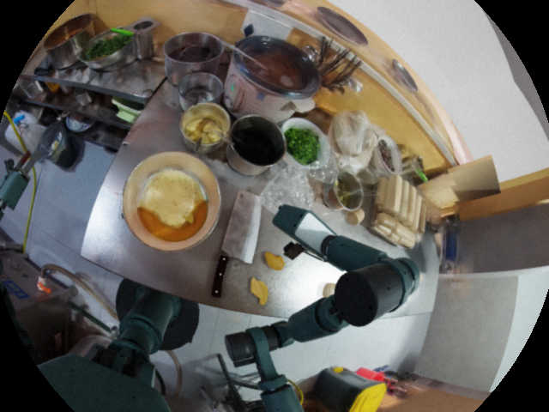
depth of the spot at 275,385
Reply in plain English. 25.5 centimeters from the camera.
Pick the farther one: the spot at 202,221 or the steel cleaver at 244,227. Reply in plain English. The steel cleaver at 244,227 is more distant.
Tell me the distance between the camera and the stacked dough roll at 401,215. Reply in plain English. That's 63.8 centimeters.
the filled metal bowl at 161,185 further than 30 centimeters from cam
Yes or no? Yes.
